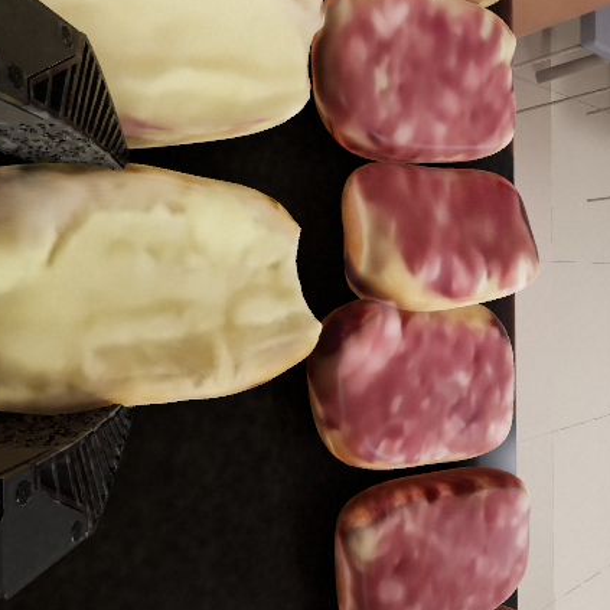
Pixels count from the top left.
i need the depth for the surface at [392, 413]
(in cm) Roughly 25.2cm.
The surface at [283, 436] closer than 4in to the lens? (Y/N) N
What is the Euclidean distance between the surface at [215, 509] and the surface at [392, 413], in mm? 80mm or so.
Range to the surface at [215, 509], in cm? 23.9cm or so.
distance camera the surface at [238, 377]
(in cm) Maybe 19.4cm.
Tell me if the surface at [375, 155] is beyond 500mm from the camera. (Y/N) N
